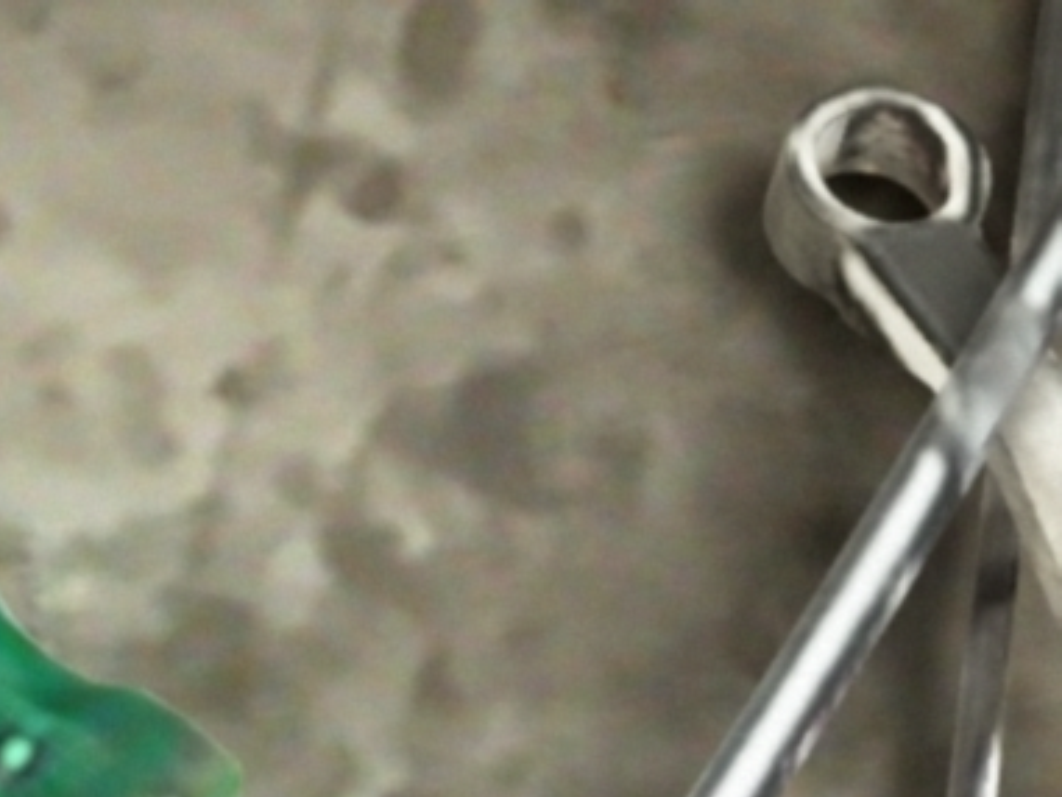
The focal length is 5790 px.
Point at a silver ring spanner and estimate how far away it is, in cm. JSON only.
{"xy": [873, 271], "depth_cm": 62.5}
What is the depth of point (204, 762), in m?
0.569
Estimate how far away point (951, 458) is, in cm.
59.8
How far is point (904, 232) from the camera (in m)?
0.628
